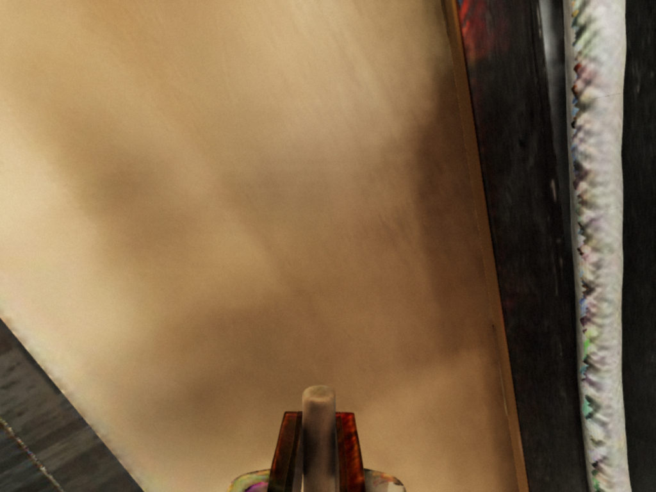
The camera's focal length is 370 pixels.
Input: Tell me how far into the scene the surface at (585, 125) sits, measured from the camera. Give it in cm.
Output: About 12.0 centimeters
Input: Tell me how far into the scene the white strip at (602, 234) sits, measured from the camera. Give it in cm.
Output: About 12.7 centimeters
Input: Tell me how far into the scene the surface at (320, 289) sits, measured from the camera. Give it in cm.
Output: About 20.0 centimeters
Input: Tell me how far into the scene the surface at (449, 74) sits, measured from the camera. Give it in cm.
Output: About 17.9 centimeters
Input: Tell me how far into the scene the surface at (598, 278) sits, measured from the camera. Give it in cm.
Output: About 13.2 centimeters
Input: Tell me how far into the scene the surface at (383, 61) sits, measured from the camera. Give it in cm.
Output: About 17.6 centimeters
